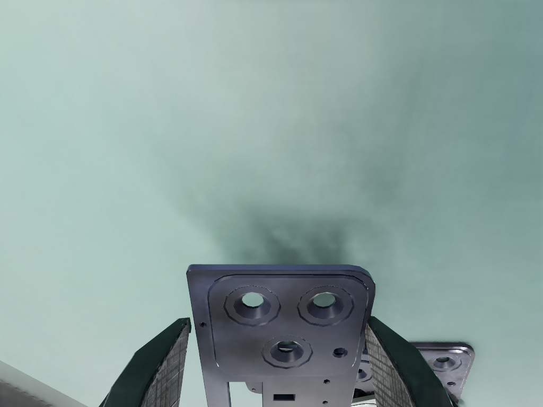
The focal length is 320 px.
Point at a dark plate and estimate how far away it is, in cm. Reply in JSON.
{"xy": [236, 334], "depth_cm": 9.4}
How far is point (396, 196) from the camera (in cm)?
11.0
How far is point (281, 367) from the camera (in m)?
0.102
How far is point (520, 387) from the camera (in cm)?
16.8
